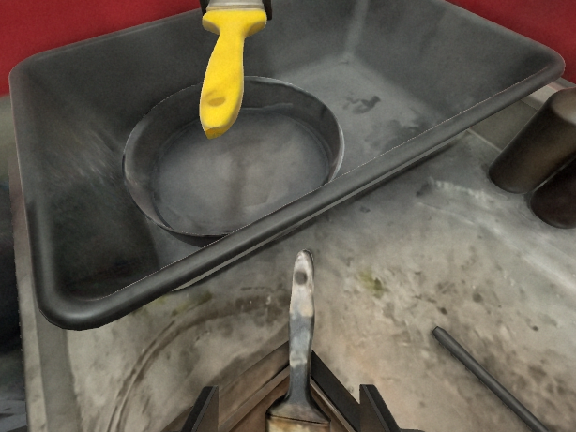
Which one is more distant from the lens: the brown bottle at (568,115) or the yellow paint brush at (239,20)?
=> brown bottle
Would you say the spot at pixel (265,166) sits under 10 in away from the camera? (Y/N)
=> N
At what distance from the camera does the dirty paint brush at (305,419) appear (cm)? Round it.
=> 21
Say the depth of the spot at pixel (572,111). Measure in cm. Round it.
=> 28
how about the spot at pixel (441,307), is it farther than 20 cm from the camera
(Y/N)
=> Y
